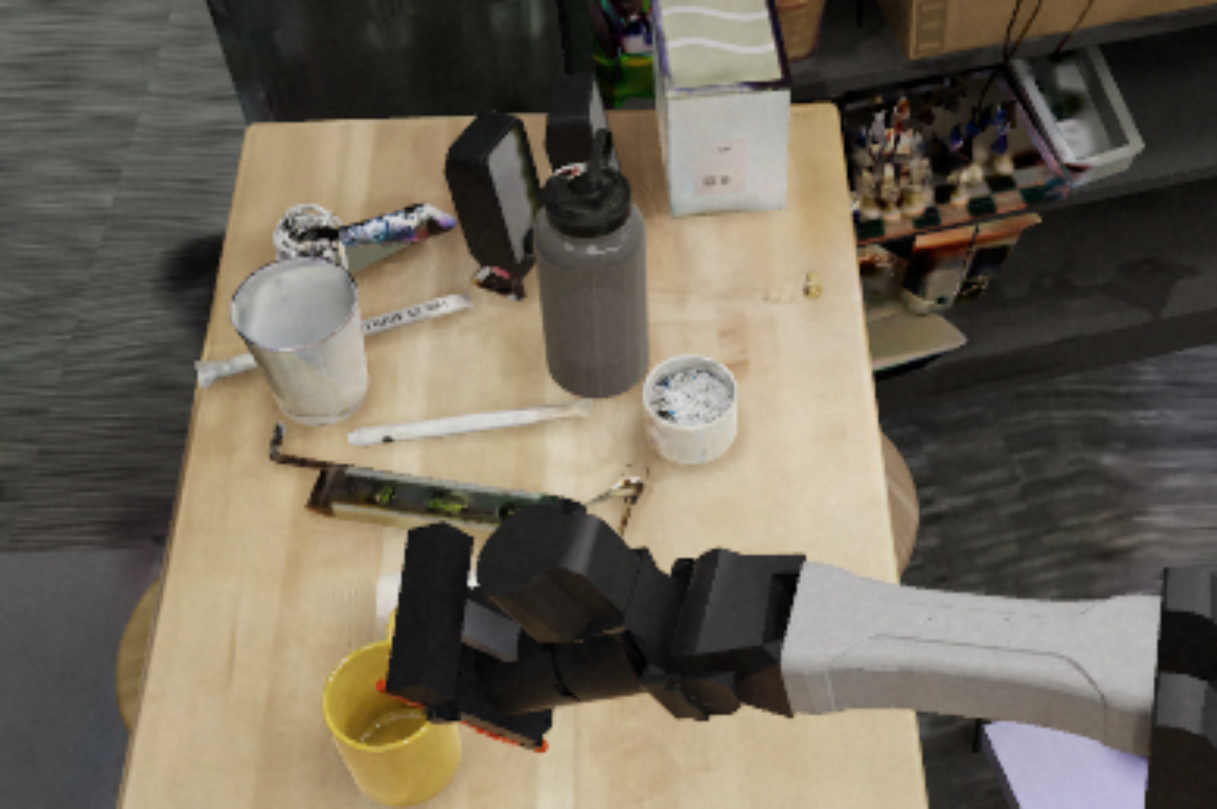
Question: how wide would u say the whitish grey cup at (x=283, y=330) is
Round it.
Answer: 0.1m.

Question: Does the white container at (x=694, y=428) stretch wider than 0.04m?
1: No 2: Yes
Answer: 2

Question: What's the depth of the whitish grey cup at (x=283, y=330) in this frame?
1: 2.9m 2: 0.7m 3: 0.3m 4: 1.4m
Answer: 4

